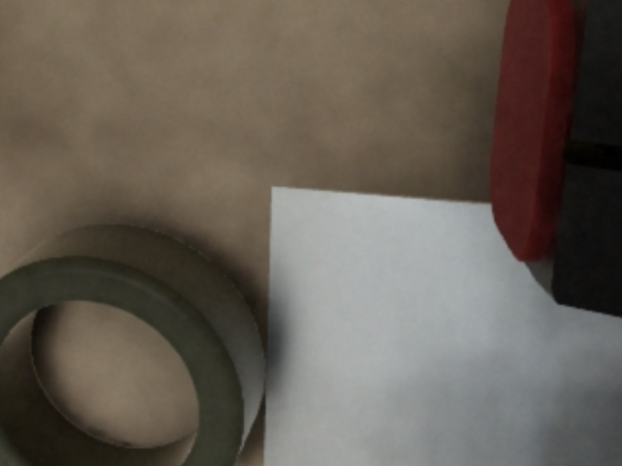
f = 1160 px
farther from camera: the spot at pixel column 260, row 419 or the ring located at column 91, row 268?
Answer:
spot at pixel column 260, row 419
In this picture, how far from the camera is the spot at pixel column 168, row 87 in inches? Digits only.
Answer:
7.9
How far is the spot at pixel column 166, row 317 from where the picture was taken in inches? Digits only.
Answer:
7.5
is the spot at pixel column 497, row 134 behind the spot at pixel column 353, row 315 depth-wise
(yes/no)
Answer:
no
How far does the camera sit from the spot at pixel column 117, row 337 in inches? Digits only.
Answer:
8.6
